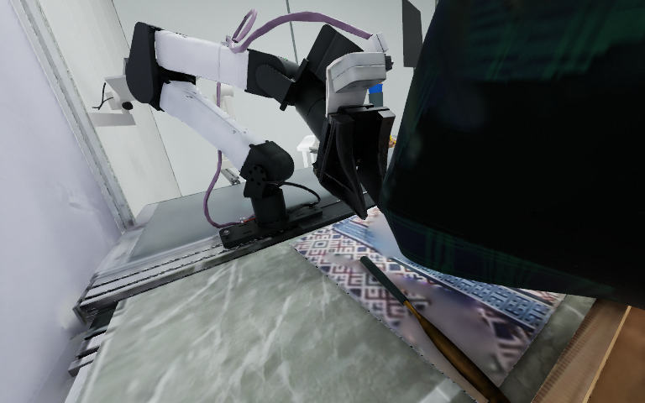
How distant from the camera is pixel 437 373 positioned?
184 mm

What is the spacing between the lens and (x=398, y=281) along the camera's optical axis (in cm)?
28.2

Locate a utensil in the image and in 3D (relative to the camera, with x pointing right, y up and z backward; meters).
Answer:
(444, 345), at (0.104, -0.123, -0.199)

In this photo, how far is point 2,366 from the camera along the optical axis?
221 millimetres

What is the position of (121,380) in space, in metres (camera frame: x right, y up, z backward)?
(-0.184, -0.164, -0.213)

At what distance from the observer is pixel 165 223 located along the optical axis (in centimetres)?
57.2

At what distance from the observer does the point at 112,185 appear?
54.3 cm

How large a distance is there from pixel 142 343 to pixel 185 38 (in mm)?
429

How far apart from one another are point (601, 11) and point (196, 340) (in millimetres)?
351

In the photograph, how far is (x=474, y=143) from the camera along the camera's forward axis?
141mm

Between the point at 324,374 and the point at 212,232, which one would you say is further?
the point at 212,232

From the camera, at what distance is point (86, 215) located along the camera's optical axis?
0.445 meters

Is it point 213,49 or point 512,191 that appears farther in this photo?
point 213,49

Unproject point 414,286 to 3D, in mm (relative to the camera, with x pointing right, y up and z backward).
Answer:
(107, -99, -271)

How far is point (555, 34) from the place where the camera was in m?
0.095

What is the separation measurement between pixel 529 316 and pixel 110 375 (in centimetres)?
39.6

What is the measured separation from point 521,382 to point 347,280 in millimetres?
173
